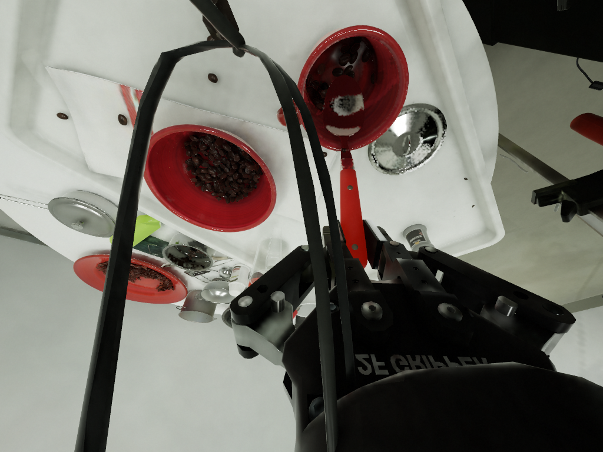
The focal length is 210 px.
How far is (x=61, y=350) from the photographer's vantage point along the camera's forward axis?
61.9cm

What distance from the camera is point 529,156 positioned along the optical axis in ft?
0.875

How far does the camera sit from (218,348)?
0.816 meters

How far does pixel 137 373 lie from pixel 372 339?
0.920 metres

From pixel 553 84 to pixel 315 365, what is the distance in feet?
4.634

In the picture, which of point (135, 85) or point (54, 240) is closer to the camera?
point (135, 85)

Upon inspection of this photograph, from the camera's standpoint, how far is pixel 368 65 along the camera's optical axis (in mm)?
222

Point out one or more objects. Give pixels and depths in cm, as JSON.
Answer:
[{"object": "red handled spoon", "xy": [335, 117], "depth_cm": 21.6}]

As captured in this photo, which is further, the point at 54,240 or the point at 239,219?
the point at 54,240

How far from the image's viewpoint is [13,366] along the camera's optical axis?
56.2 cm

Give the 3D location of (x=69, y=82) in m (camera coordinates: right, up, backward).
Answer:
(-0.251, 0.156, -0.229)

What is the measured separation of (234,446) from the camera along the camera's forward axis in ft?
2.228

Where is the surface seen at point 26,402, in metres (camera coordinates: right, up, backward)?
(-0.705, -0.452, -0.540)

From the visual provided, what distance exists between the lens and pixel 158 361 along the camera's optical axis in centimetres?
70.9

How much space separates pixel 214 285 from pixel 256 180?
0.346m

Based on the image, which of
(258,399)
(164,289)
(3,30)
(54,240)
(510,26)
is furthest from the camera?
(258,399)

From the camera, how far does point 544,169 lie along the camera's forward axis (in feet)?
0.812

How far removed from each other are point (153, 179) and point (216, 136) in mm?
98
